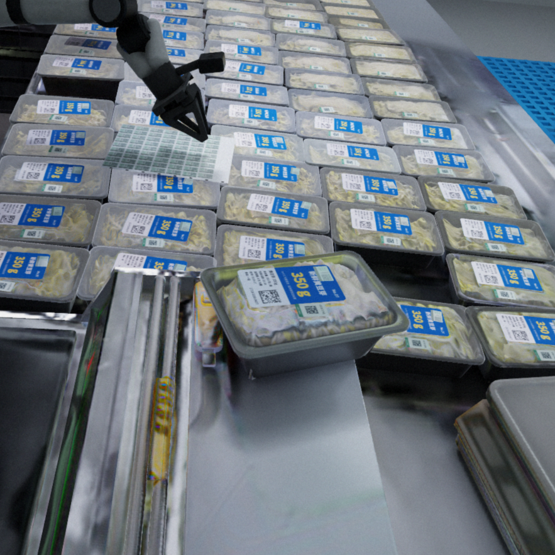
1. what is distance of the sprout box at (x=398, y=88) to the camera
The depth is 1.636 m.
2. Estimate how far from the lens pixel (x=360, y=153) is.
1.332 m.
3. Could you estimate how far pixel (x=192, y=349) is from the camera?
Its depth is about 0.698 m.
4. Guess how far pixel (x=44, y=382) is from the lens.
I'd say 0.721 m.
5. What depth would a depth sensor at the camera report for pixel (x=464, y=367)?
It's about 0.915 m away.
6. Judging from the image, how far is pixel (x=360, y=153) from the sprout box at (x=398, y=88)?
Approximately 0.389 m.
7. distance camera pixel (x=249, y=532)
Approximately 0.540 m.
